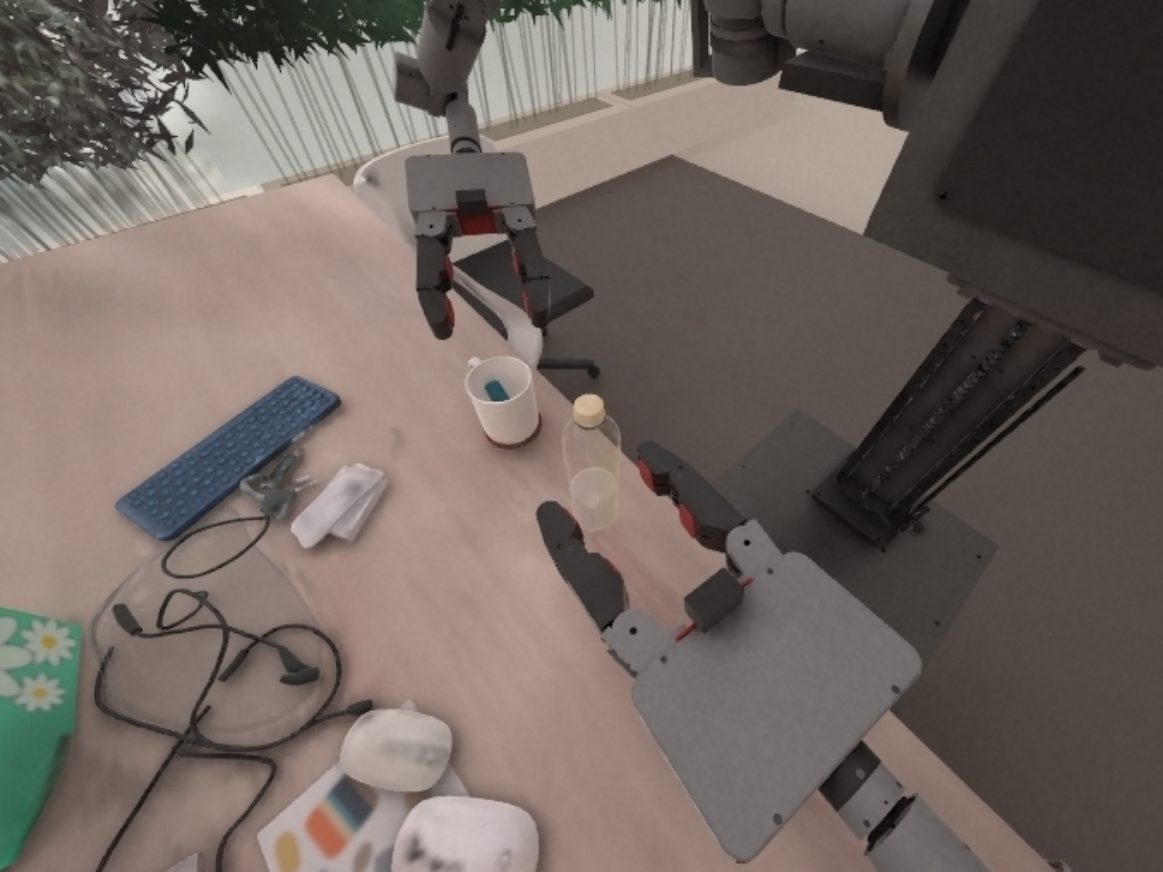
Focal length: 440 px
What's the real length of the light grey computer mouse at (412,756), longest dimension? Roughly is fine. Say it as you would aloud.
ten centimetres
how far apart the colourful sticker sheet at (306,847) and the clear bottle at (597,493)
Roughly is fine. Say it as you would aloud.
forty centimetres
